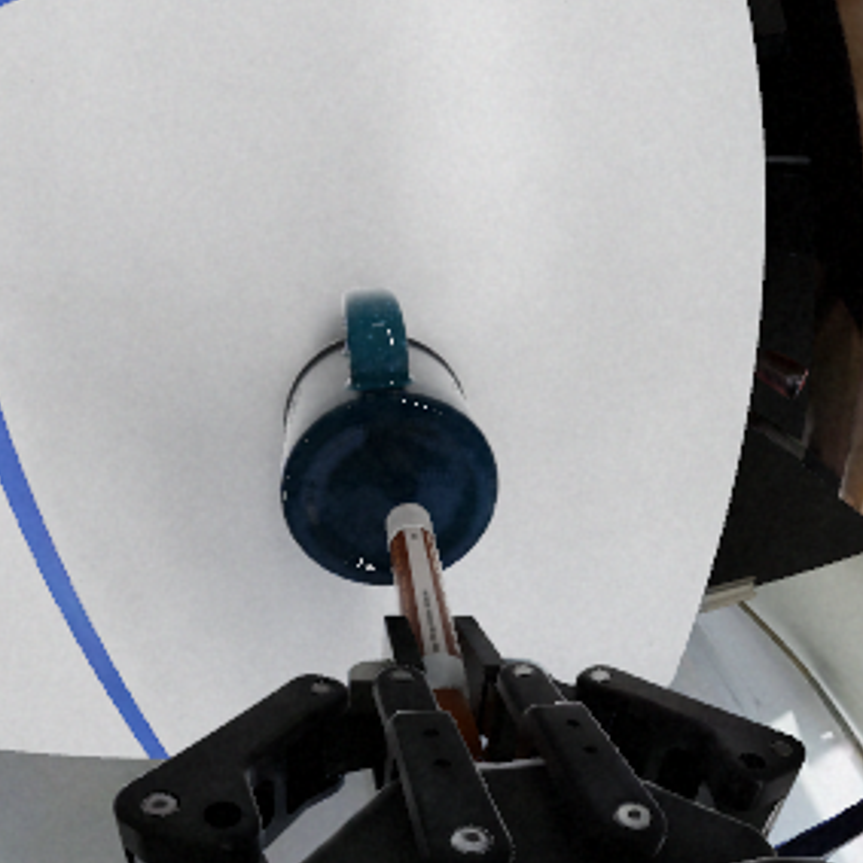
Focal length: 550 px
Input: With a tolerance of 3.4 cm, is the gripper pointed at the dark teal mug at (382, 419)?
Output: No.
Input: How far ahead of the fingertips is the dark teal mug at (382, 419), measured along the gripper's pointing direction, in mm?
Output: 58 mm.
